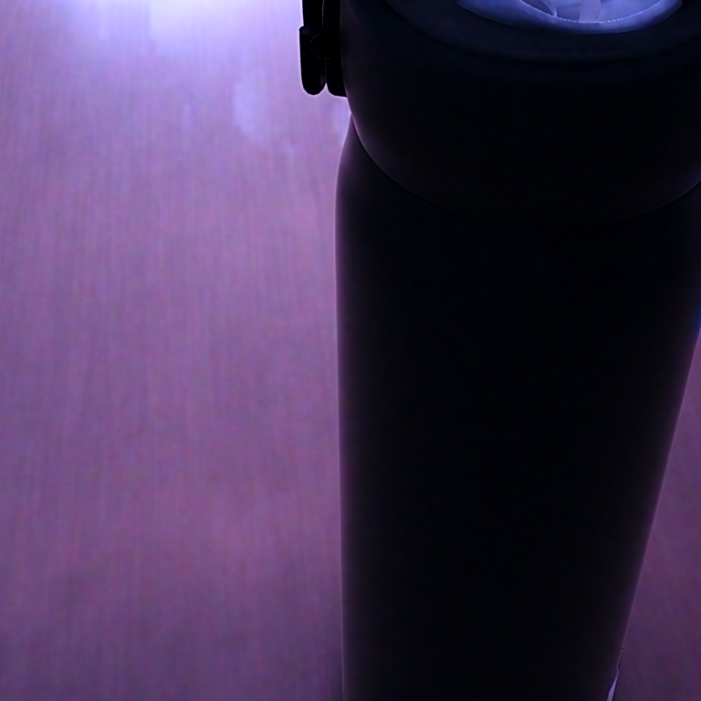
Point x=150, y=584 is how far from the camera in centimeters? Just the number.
37.5
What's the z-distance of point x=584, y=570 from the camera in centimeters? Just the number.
26.2
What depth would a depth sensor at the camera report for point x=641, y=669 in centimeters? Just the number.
35.5
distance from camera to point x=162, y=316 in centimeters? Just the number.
45.0
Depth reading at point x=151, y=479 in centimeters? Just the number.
40.1
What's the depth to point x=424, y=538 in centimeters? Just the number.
25.8
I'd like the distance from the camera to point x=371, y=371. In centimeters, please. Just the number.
24.0
